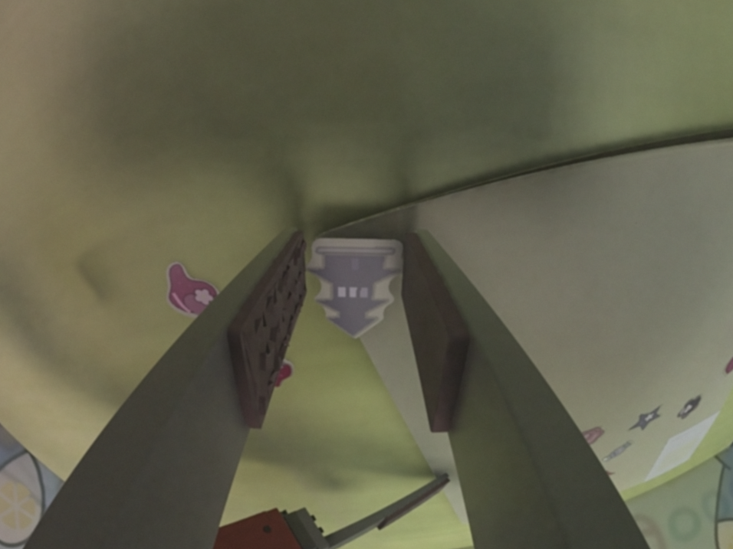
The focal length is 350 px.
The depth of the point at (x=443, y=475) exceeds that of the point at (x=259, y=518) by 6 cm.
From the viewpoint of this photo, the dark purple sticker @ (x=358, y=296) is 10 cm away.
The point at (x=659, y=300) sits 12 cm from the camera.
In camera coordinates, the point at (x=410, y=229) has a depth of 11 cm.
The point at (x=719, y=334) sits 12 cm from the camera.
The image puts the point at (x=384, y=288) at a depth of 10 cm.
